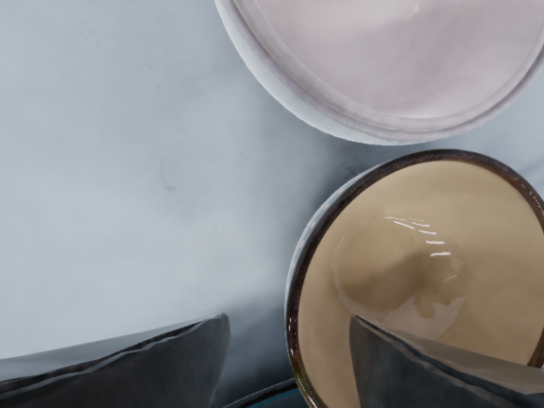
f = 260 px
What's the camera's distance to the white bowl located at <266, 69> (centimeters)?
7.0

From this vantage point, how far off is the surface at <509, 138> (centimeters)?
14.6

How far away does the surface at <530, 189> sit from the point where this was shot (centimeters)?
8.4

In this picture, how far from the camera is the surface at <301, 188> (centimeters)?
13.9

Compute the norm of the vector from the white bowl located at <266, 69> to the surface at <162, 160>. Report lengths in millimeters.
81

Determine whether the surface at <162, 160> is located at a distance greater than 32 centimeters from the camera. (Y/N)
N

